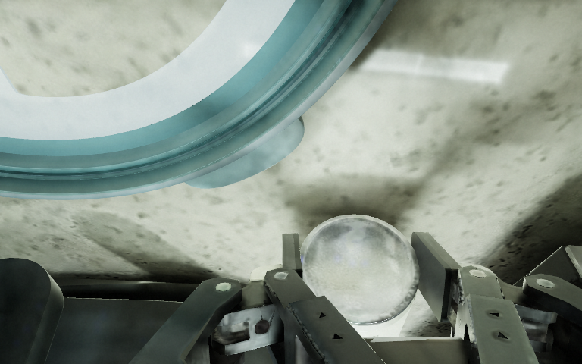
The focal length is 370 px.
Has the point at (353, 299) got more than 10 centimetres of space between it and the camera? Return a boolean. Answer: true
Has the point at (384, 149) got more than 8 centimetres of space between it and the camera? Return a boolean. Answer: true
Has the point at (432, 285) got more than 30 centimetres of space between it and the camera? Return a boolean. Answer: false
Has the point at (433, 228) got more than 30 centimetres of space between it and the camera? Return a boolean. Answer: false
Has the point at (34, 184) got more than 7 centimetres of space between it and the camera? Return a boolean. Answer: true
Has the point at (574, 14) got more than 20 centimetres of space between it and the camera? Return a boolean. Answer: false
